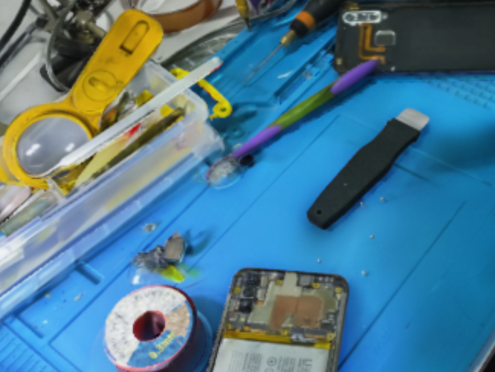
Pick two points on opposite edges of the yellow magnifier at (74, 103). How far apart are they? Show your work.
Real size ≈ 14.9 cm
Endpoints: (13, 174), (151, 16)
Apparent size = √((151 − 13)² + (174 − 16)²) = 210 px
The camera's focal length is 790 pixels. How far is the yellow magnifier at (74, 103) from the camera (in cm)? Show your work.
Depth = focal length × real size / apparent size = 790 × 14.9 / 210 = 56.1 cm
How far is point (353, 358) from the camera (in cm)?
45.4
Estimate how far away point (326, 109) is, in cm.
59.8
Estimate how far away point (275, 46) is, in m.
0.657
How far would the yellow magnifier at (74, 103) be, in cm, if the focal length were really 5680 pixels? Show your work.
Depth = focal length × real size / apparent size = 5680 × 14.9 / 210 = 403.0 cm
